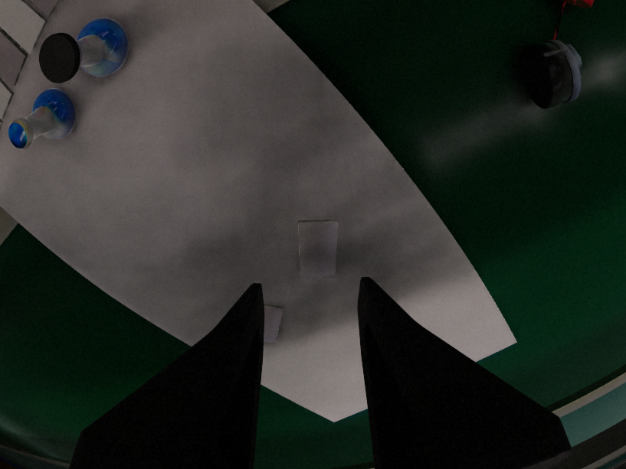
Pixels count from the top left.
Query: how much deeper in the frame is the surface at (545, 337) than the surface at (158, 260)
Result: About 52 millimetres
Query: Estimate depth: the blue knob @ (57, 107).
Result: About 92 millimetres
Query: From this vantage point, how far off is the surface at (599, 416)?
Result: About 341 millimetres
